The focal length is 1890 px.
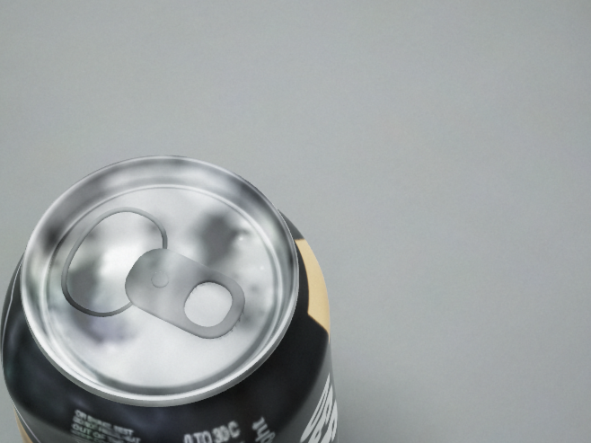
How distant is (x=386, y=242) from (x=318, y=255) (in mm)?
19

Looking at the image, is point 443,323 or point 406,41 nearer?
point 443,323

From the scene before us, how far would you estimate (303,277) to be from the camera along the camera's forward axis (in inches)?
14.82

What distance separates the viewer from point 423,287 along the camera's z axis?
1.638ft

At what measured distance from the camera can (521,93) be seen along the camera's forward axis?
1.740 ft

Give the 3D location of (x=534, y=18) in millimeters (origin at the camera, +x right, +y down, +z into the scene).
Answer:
(69, -58, 543)

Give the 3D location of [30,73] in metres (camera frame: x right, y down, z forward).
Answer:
(-0.075, -0.042, 0.534)

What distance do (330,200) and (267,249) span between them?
137 millimetres

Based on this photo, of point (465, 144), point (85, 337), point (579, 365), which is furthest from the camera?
point (465, 144)

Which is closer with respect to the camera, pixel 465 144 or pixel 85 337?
pixel 85 337

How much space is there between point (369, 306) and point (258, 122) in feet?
0.213

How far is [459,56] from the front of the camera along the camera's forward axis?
537 millimetres

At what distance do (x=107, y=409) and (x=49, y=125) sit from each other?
177mm

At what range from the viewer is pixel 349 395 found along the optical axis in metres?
0.483

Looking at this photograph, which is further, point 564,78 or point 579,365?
point 564,78

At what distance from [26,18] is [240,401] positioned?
21.3 cm

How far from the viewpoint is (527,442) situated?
18.76 inches

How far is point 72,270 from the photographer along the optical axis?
0.374 m

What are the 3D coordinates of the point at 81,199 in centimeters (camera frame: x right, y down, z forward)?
(-4.3, -0.4, 38.1)

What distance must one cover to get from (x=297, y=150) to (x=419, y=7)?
0.197 feet

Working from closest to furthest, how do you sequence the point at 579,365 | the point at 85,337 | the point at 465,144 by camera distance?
the point at 85,337, the point at 579,365, the point at 465,144

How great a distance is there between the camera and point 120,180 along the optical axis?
0.383 meters

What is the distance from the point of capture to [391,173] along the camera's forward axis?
1.696 ft
